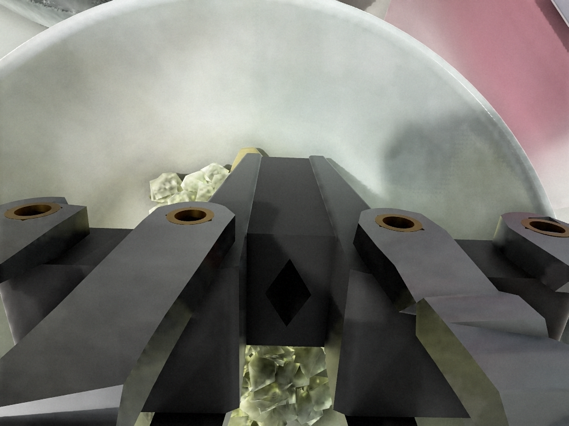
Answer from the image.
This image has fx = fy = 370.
**Question:** What's the range from the camera to point x=67, y=421?
(a) 1.3 inches (b) 0.8 inches (c) 1.9 inches
**Answer:** (b) 0.8 inches

**Question:** Which of point x=22, y=211 or point x=308, y=355 is the shorter distance from the camera?
(a) point x=308, y=355 (b) point x=22, y=211
**Answer:** (b) point x=22, y=211

**Question:** How far does point x=60, y=74 lie from the point of view of this shot?
(a) 6.5 inches (b) 1.4 inches (c) 3.1 inches
**Answer:** (c) 3.1 inches

**Question:** Tell me the distance from the viewpoint to point x=441, y=163.
(a) 2.0 inches (b) 3.5 inches
**Answer:** (b) 3.5 inches

